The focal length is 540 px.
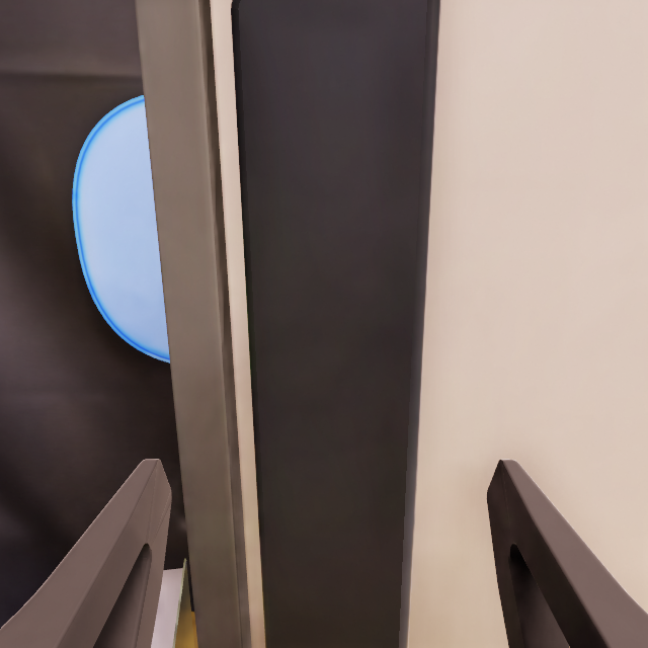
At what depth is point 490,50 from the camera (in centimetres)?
10.1

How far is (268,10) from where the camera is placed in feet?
0.25

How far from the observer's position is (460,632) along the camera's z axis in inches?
5.62

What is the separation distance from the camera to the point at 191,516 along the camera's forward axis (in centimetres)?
15.6

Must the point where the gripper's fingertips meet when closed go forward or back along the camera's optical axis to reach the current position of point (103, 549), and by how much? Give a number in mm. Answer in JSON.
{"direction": "back", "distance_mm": 27}

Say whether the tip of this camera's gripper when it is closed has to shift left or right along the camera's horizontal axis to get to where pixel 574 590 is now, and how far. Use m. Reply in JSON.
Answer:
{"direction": "right", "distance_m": 0.034}

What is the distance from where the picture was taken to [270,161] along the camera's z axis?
0.08m

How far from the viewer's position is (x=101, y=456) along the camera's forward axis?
0.73 metres

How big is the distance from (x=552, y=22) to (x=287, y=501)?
3.95 inches

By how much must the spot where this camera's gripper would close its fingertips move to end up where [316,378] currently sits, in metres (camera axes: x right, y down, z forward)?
(-0.002, -0.022, -0.018)

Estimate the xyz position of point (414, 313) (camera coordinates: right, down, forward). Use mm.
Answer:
(14, -2, 84)

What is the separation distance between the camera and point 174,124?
12.2cm

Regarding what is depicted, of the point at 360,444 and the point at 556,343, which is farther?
the point at 556,343

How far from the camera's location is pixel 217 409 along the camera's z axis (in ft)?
0.47

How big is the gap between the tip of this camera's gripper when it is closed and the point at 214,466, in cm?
5.0

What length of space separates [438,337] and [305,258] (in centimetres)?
4.7

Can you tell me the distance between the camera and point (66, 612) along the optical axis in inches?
2.85

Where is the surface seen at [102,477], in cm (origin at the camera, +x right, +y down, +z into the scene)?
(-30.1, 20.9, 73.4)

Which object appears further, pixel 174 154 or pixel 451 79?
pixel 174 154

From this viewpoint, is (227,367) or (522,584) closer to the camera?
(522,584)

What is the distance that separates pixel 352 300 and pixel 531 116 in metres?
0.05

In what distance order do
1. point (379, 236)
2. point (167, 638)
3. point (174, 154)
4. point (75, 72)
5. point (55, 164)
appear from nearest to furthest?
point (379, 236), point (174, 154), point (167, 638), point (75, 72), point (55, 164)

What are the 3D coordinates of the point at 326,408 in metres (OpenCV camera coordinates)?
(0.000, 0.015, 0.093)

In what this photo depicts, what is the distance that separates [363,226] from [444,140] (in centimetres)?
3.9

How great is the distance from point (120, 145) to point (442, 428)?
1.755 ft

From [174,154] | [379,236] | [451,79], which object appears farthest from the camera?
[174,154]
